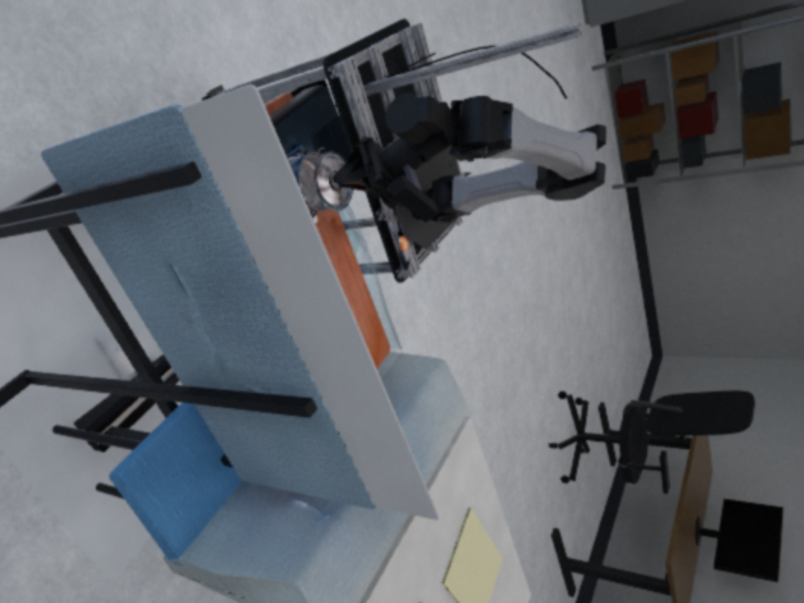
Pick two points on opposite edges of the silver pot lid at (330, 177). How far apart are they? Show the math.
Actual size ~ 9.7 cm
Opposite edges: (324, 152), (339, 209)
Size in the image = sqrt((339 - 324)**2 + (209 - 152)**2) = 59 px
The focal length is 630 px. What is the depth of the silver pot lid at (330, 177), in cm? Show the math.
Depth = focal length * actual size / size in the image = 630 * 9.7 / 59 = 103.6 cm
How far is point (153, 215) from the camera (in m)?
0.849
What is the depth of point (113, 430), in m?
1.545
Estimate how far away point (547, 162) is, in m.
0.970
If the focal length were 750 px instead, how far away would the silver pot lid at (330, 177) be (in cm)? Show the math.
Depth = focal length * actual size / size in the image = 750 * 9.7 / 59 = 123.3 cm
